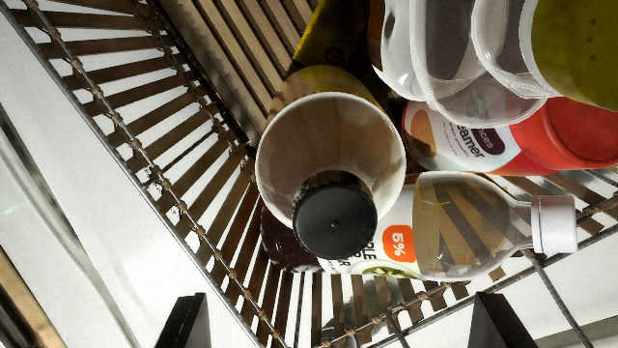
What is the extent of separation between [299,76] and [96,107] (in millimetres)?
114

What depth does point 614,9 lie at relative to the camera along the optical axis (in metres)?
0.09

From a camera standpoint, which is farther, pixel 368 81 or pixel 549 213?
pixel 368 81

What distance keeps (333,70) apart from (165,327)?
0.696ft

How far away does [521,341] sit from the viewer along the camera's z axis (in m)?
0.09

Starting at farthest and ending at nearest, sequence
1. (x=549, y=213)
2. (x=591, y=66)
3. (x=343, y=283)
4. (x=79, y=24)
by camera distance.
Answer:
1. (x=343, y=283)
2. (x=79, y=24)
3. (x=549, y=213)
4. (x=591, y=66)

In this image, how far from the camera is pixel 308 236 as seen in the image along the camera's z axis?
0.528 feet

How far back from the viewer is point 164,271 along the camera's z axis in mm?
392

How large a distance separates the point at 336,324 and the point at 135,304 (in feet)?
0.61

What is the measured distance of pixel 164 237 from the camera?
38.3cm

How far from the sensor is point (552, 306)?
0.41m

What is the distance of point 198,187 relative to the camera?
370mm

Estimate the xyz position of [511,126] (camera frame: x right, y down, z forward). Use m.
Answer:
(0.096, -0.023, 0.223)

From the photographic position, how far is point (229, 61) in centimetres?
33.0

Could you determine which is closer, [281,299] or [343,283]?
[281,299]

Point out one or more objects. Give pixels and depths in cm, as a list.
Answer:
- slatted basket [205,45]: 32.7 cm

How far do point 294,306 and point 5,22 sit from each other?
30.5cm

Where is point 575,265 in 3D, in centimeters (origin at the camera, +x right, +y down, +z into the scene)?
(22.3, 7.6, 39.4)
